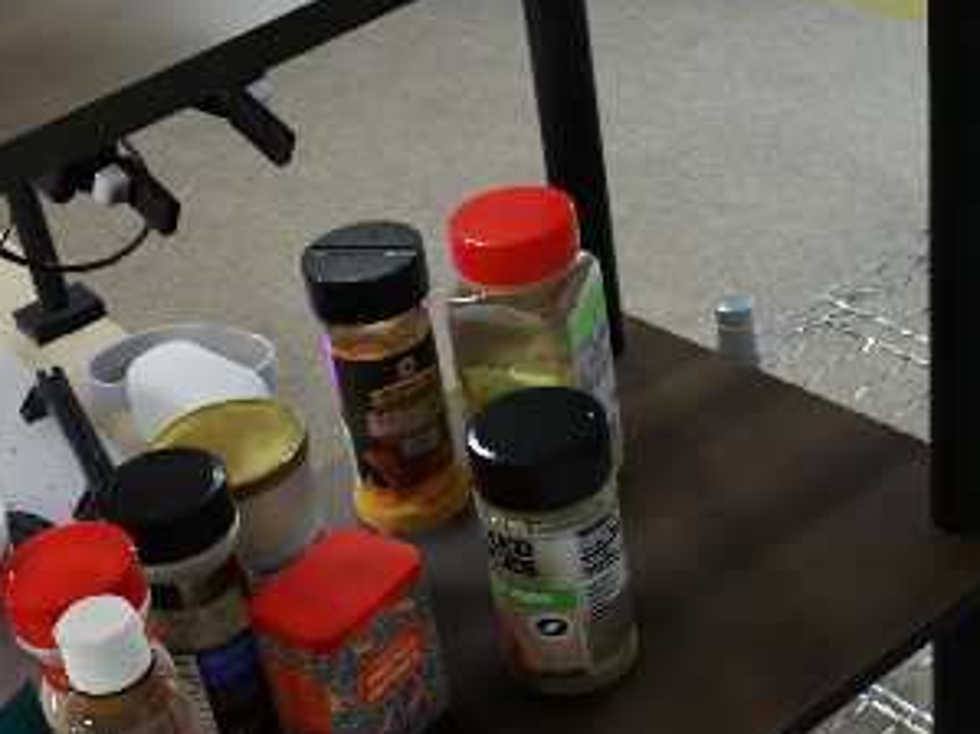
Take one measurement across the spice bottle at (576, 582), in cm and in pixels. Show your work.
True size ≈ 5.2 cm
Edge pixels: (495, 596), (625, 575)
Size in the image = √((625 − 495)² + (596 − 575)²) = 132 px
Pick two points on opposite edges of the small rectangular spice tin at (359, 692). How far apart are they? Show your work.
True size ≈ 6.9 cm
Edge pixels: (278, 715), (442, 669)
Size in the image = √((442 − 278)² + (715 − 669)²) = 170 px
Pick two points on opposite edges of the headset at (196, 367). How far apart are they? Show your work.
True size ≈ 17.6 cm
Edge pixels: (95, 405), (268, 341)
Size in the image = √((268 − 95)² + (405 − 341)²) = 184 px
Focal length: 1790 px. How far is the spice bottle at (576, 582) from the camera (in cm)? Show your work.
Depth = focal length × true size ÷ size in the image = 1790 × 5.2 ÷ 132 = 70.5 cm
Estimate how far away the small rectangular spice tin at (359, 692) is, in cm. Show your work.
Depth = focal length × true size ÷ size in the image = 1790 × 6.9 ÷ 170 = 72.7 cm
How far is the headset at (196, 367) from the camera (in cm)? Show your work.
Depth = focal length × true size ÷ size in the image = 1790 × 17.6 ÷ 184 = 171.2 cm
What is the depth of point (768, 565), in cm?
77.1
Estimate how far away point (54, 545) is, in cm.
66.3
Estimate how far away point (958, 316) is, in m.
0.699
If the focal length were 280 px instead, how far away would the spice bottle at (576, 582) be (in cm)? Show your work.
Depth = focal length × true size ÷ size in the image = 280 × 5.2 ÷ 132 = 11.0 cm
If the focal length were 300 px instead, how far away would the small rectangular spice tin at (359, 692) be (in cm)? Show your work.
Depth = focal length × true size ÷ size in the image = 300 × 6.9 ÷ 170 = 12.2 cm
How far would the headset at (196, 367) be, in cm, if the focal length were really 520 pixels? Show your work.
Depth = focal length × true size ÷ size in the image = 520 × 17.6 ÷ 184 = 49.7 cm
